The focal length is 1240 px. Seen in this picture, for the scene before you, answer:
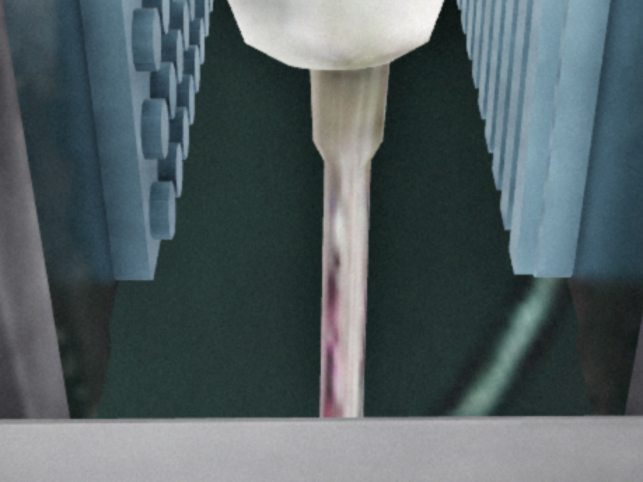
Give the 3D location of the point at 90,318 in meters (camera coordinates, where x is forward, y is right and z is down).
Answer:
(0.060, -0.011, 0.004)

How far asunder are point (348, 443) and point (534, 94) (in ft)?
0.13

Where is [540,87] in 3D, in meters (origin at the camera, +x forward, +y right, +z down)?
(0.061, 0.011, -0.008)

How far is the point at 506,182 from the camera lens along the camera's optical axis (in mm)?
71

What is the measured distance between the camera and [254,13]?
107 mm

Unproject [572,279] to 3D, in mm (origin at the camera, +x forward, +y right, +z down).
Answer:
(67, 14, 2)

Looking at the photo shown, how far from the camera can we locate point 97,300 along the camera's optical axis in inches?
2.45

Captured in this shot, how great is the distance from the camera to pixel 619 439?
25 mm

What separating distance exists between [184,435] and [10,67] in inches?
0.95

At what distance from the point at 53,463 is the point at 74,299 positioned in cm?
3.2

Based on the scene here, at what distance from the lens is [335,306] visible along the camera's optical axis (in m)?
0.12

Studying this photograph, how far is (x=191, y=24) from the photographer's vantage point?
8.4 centimetres

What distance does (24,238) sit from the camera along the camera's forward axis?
5.0 cm

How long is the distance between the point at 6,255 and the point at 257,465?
0.03 m

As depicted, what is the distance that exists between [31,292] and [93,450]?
0.088ft

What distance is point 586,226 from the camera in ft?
0.21

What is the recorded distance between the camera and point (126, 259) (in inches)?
2.62
